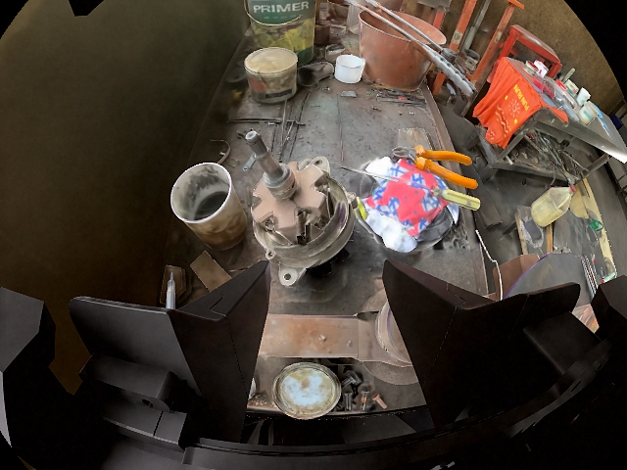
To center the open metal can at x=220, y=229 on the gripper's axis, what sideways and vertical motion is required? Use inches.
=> 4.6 in to the left; 2.0 in down
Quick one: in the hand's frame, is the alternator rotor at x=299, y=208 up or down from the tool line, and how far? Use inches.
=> 0.7 in down
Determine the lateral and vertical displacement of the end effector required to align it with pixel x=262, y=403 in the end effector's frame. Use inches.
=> 2.8 in to the left; 10.4 in down
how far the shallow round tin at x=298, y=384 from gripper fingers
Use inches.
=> 9.4 in
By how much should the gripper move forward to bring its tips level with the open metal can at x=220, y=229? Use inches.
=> 8.1 in
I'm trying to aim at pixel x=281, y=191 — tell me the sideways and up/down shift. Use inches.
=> 1.3 in to the left; 0.1 in up
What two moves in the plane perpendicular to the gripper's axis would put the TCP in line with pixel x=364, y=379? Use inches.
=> 2.7 in to the right; 9.5 in down
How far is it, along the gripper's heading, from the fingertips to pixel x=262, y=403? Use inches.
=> 3.7 in
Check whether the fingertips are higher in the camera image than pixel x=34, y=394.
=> yes
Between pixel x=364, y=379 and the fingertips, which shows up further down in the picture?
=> pixel x=364, y=379
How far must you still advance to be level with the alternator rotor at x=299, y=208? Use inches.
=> 7.0 in
